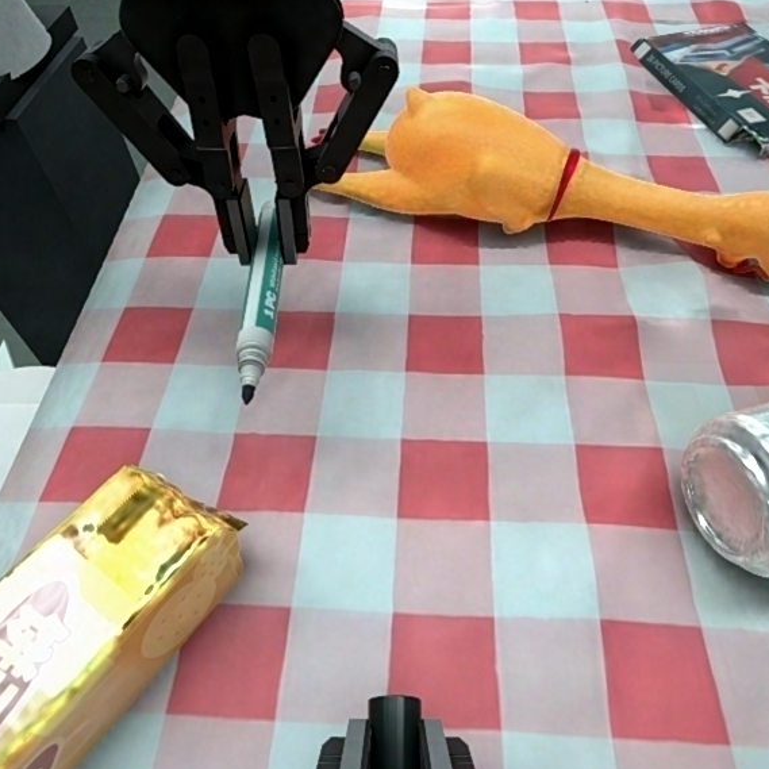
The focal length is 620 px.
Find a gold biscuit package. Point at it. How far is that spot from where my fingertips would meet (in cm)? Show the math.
Where the fingertips would meet: at (394, 764), depth ≈ 17.7 cm
Gold biscuit package: at (127, 612), depth ≈ 20.3 cm
Ahead = object depth − fingertip depth = 20.3 − 17.7 = 2.6 cm
Right of the fingertips ≈ -8.8 cm
Down from the fingertips ≈ -3.4 cm
Straight-line distance = √(ahead² + right² + down²) = √(2.6² + (-8.8)² + (-3.4)²) = 9.8 cm
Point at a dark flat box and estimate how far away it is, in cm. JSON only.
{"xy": [731, 84], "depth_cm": 46.2}
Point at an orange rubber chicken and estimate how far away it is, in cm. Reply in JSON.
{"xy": [526, 162], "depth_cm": 34.6}
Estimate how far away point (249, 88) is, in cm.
24.7
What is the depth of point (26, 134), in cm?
50.1
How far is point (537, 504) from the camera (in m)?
0.27
